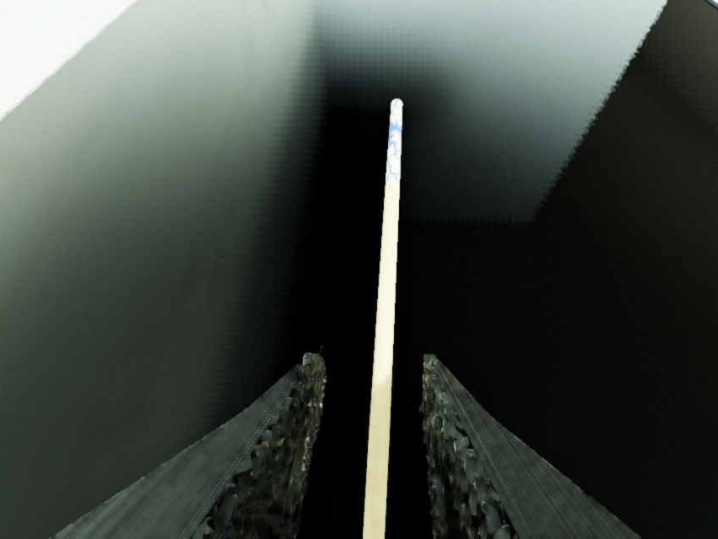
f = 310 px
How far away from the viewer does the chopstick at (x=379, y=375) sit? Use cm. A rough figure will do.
10 centimetres

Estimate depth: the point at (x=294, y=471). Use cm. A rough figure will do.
8 centimetres

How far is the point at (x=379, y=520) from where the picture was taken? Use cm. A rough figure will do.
8 centimetres

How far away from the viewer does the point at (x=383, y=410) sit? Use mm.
97 millimetres

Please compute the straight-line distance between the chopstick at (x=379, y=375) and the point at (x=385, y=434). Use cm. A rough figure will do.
2 centimetres

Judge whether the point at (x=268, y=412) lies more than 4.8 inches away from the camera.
no

